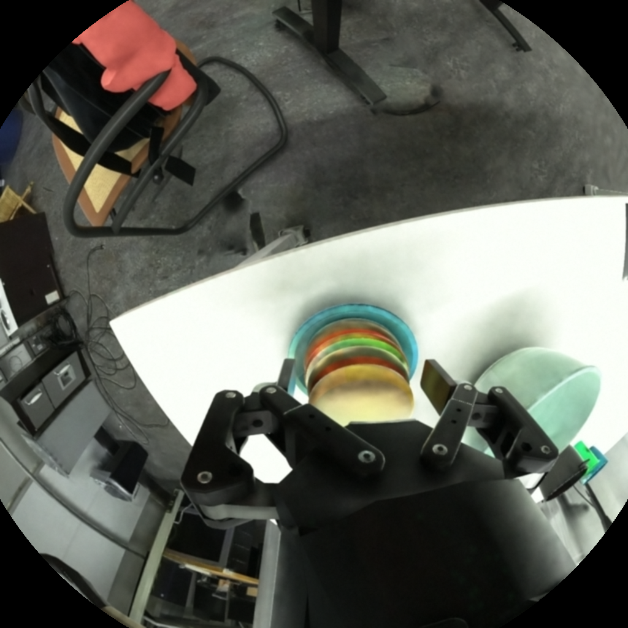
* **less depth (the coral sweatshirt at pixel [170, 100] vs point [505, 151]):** the coral sweatshirt at pixel [170, 100]
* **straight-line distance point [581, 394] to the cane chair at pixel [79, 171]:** 0.703 meters
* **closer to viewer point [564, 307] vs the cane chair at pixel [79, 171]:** point [564, 307]
